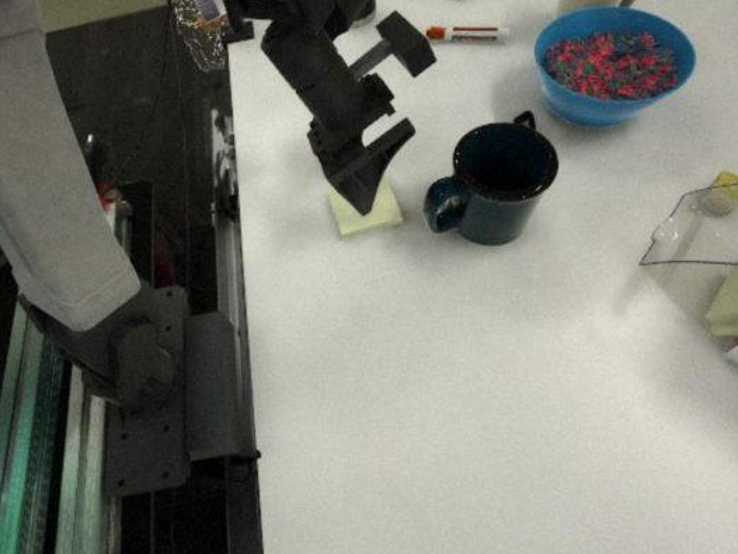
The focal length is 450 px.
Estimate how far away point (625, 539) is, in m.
0.376
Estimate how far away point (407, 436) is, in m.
0.435
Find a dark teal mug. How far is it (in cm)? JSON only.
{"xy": [479, 212], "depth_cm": 47.1}
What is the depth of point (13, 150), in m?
0.222
